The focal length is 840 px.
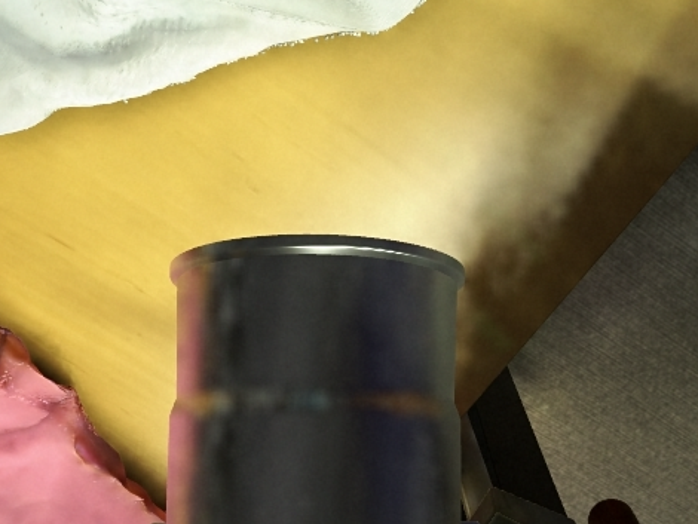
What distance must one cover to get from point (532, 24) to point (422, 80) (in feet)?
0.15

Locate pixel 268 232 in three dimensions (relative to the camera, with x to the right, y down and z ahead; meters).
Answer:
(-0.034, -0.012, 0.347)

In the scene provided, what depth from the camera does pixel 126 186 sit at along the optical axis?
1.109 feet

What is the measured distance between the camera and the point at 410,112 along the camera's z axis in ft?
1.08

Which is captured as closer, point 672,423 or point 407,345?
point 407,345

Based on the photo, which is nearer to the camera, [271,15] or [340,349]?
[340,349]

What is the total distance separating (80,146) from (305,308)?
0.23 m

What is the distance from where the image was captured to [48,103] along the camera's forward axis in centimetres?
31.0

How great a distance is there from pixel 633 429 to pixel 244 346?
124.7 centimetres

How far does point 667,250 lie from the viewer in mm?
1167

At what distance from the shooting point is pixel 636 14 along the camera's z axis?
1.049ft

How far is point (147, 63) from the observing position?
306 millimetres

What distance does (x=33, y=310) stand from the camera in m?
0.36

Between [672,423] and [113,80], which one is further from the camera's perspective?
[672,423]

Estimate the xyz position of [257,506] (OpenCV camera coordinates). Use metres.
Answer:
(-0.014, 0.039, 0.130)

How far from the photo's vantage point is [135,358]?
0.37 metres
